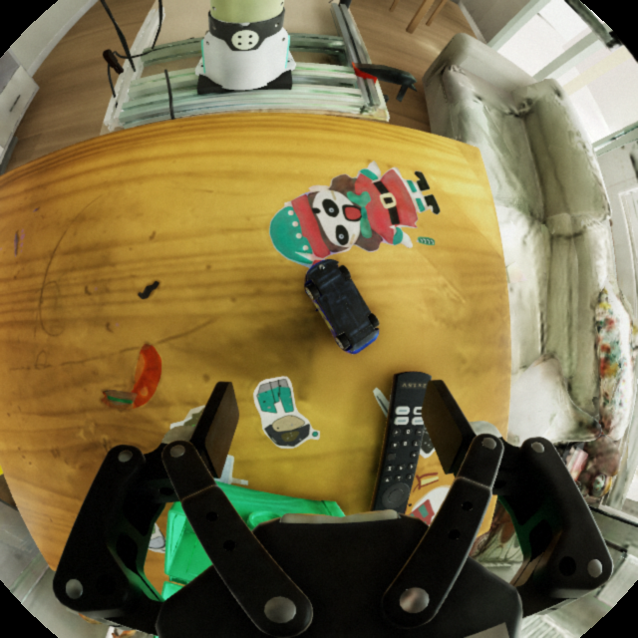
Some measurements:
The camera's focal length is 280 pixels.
[request] What's the left-right separation from the fingertips to the toy car at <331, 297>?
[reply] 0.3 centimeters right.
[request] What's the left-right separation from the fingertips to the surface at <85, 330>?
[reply] 19.9 centimeters left.
[request] What's the left-right separation from the fingertips to the surface at <394, 481>?
[reply] 6.0 centimeters right.
[request] Is the separation between the surface at <329, 170> and the tool tip below 10 centimeters?
[reply] No.
[request] How far forward along the gripper's axis does the toy car at <331, 297> sit relative to the gripper's fingertips?
[reply] 8.0 centimeters.
[request] Would moving the gripper 2 centimeters in its pointing direction leave it still before the surface at <394, 481>?
[reply] Yes.
[request] Given the gripper's current pointing direction, how far ahead of the fingertips is the surface at <85, 330>?
[reply] 5.2 centimeters.
